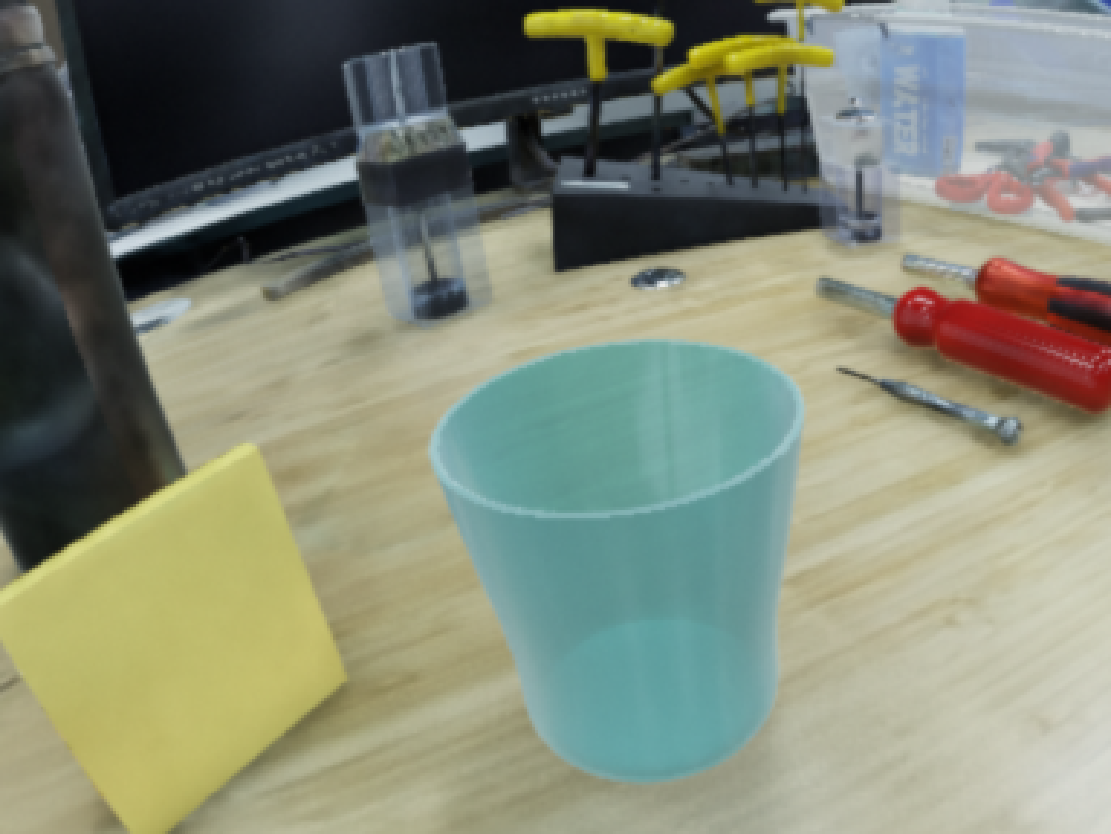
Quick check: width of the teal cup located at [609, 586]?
Roughly 0.063m.
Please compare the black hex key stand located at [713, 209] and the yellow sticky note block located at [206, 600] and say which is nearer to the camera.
The yellow sticky note block.
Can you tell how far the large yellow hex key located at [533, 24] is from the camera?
Roughly 0.500m.
